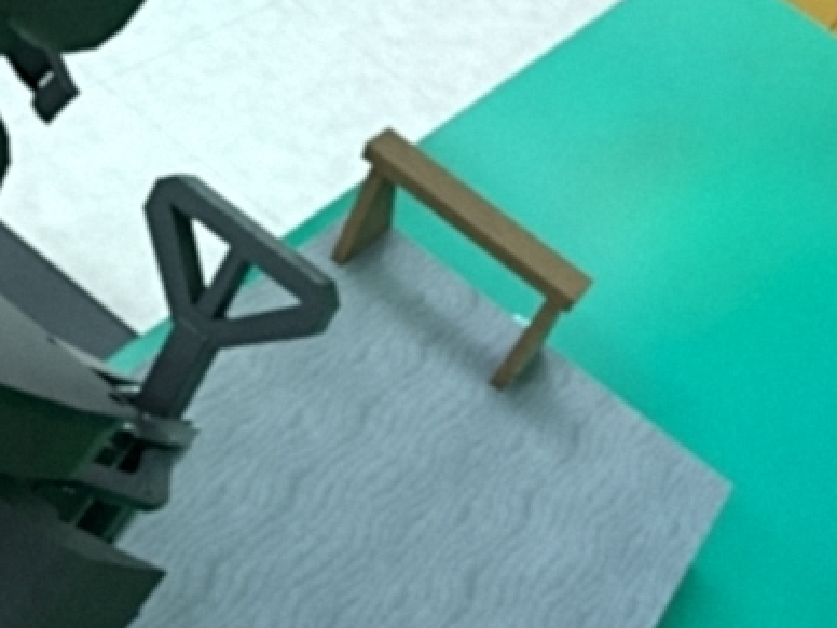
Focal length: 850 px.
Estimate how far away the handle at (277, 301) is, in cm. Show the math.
True size ≈ 5.4 cm
Opposite edges: (164, 296), (340, 305)
Size in pixels = √((340 − 164)² + (305 − 296)²) = 176 px
Distance from the camera = focal length × true size / size in pixels = 850 × 5.4 / 176 = 26.1 cm
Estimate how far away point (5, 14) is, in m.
0.107
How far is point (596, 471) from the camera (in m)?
0.521
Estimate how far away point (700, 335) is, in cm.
73.5
